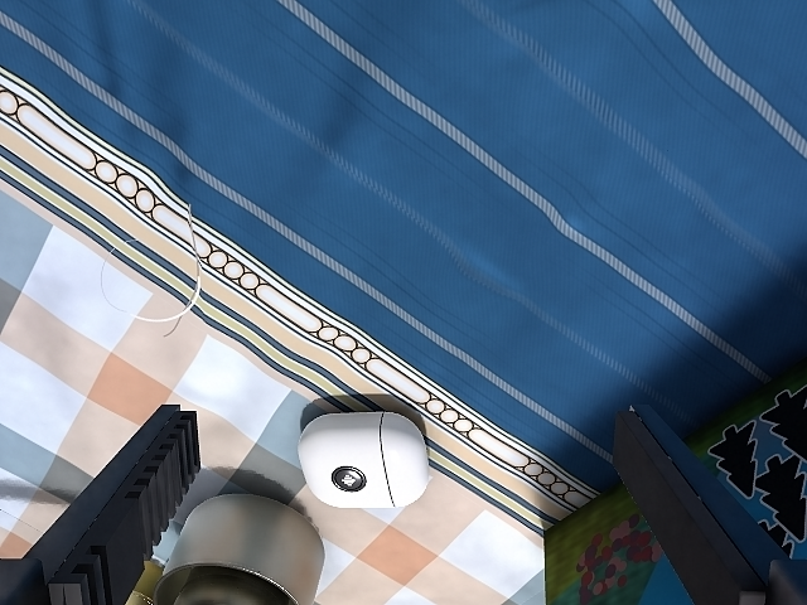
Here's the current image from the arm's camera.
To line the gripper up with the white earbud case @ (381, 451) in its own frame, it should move 1 centimeter left and 8 centimeters down.
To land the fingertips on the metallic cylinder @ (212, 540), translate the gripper 9 centimeters left, 13 centimeters down and 16 centimeters forward.
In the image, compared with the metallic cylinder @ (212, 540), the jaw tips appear higher.
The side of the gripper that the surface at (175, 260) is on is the left.
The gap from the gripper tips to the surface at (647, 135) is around 15 centimeters.
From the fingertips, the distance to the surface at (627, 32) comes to 15 centimeters.
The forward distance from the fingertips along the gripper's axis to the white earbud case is 15 centimeters.
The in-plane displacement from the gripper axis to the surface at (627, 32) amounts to 7 centimeters right and 8 centimeters up.
